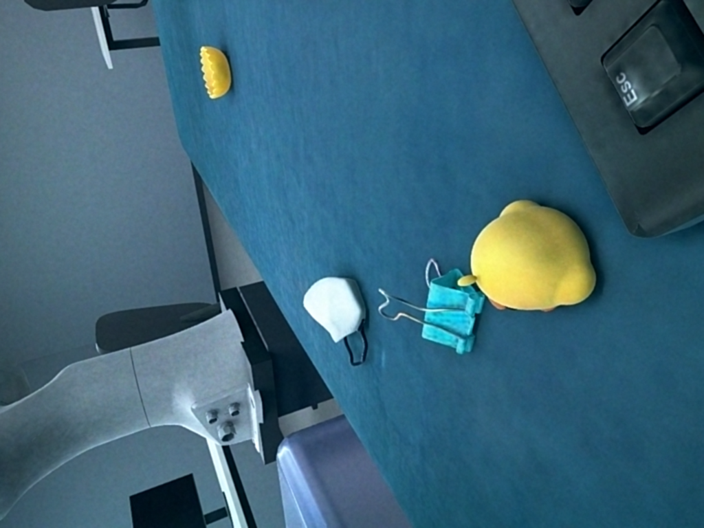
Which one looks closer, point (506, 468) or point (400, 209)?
point (506, 468)

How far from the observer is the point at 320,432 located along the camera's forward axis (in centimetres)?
64.7

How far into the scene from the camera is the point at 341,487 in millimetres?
580

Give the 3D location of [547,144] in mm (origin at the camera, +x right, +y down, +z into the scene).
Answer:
(59, -36, 164)

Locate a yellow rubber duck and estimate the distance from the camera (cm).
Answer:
(518, 253), 15.2 cm

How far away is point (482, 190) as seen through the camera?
0.653 feet

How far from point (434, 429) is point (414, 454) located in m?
0.044

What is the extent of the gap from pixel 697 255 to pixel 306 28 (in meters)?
0.256

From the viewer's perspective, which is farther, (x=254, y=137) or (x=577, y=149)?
(x=254, y=137)

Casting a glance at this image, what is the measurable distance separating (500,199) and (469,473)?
0.469 ft

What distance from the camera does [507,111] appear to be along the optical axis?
0.177 m

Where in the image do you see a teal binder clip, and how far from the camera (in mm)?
(443, 306), 223 mm

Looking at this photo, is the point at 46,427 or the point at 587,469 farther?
the point at 46,427

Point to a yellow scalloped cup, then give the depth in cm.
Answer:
(216, 72), 50.1 cm

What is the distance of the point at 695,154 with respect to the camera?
0.344ft

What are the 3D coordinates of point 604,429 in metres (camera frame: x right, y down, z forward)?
(0.080, 0.052, 0.171)

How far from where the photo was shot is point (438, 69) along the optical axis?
0.678 feet

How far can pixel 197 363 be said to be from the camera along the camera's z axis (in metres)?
0.706

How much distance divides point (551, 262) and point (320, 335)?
315 millimetres

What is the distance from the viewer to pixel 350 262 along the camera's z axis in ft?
1.127
